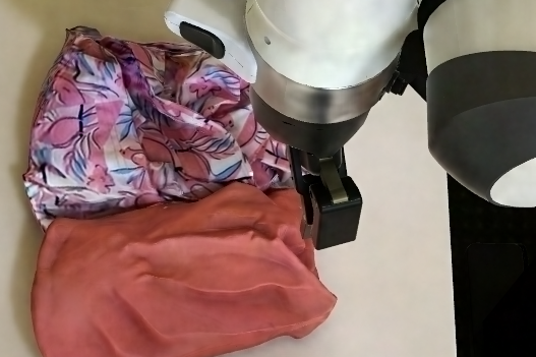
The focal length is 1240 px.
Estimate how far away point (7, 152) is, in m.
1.14
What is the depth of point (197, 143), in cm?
108.5
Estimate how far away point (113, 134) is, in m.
1.07
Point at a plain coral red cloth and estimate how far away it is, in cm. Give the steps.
Location: (255, 277)
Edges: (30, 311), (314, 254)
Size in pixels = sqrt((314 - 30)**2 + (311 - 254)**2) = 290 px
True size ~ 23.8 cm
Distance from the camera = focal length * true size / size in pixels = 1240 * 23.8 / 290 = 101.8 cm
